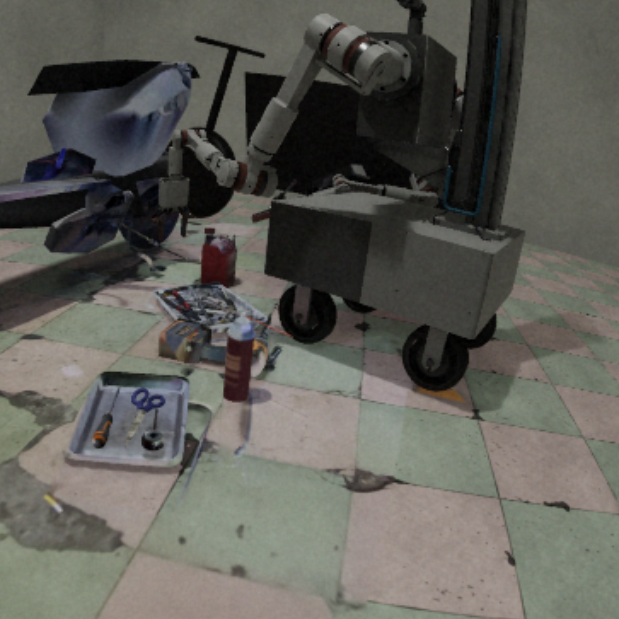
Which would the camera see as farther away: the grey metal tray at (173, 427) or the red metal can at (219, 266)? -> The red metal can
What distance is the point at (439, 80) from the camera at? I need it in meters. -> Approximately 1.24 m
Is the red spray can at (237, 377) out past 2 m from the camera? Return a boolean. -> False
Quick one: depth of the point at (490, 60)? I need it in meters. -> Approximately 1.14 m
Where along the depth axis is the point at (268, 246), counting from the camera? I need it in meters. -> Approximately 1.32 m
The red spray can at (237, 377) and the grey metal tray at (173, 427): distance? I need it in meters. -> Approximately 0.18 m
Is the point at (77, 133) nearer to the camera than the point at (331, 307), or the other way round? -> The point at (331, 307)
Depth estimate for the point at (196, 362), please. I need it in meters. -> Approximately 1.25 m
